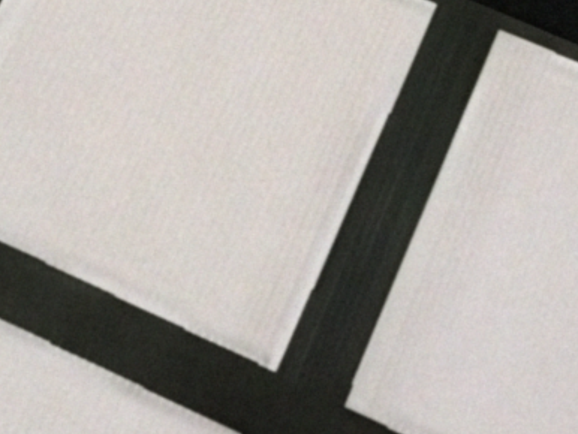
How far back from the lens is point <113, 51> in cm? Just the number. 19.8
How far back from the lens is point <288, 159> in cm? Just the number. 19.5
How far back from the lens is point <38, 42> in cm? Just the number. 19.8
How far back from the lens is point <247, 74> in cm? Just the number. 19.8
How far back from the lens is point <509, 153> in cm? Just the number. 19.7
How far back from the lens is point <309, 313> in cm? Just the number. 19.1
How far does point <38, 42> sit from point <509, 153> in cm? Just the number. 10.0
